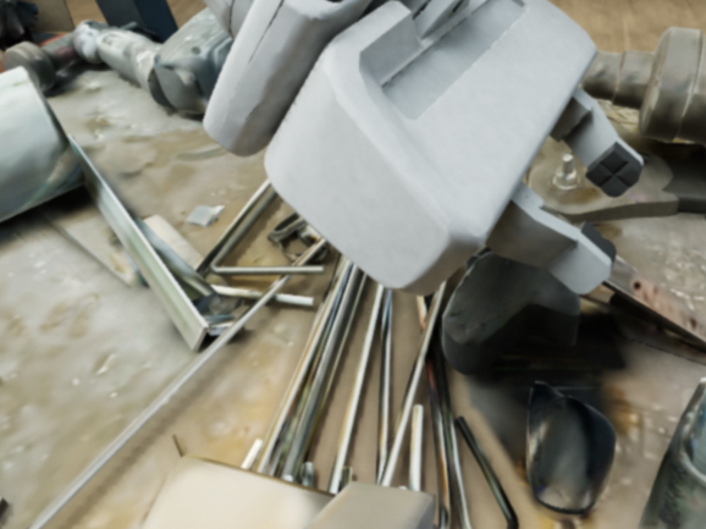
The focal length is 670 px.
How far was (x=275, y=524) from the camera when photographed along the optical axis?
227 millimetres

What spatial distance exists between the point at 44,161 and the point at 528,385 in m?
0.416

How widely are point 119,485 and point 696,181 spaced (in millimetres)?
458

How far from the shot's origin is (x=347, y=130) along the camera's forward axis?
7.51 inches

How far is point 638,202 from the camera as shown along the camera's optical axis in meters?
0.506

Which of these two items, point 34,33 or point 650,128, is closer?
point 650,128

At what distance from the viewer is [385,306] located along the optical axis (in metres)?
0.463

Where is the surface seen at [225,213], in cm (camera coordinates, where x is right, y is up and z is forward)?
(-10.8, 4.4, 57.3)

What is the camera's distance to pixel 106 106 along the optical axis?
0.743 metres

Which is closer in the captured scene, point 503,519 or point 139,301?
point 503,519

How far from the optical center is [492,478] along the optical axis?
0.358 metres

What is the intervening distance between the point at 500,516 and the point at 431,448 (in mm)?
53

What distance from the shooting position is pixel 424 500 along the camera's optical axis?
21.3cm

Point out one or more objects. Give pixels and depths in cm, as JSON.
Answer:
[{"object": "long metal rod", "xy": [420, 357], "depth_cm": 41.5}, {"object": "long grey metal channel", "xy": [147, 263], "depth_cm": 51.6}, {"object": "metal hook", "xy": [507, 511], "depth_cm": 34.4}]

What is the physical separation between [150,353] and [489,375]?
22.6 centimetres

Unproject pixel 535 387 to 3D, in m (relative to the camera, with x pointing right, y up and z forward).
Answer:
(0.105, -0.071, 0.385)

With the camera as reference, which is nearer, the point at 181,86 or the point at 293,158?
the point at 293,158

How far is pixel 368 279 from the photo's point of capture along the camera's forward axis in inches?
19.46
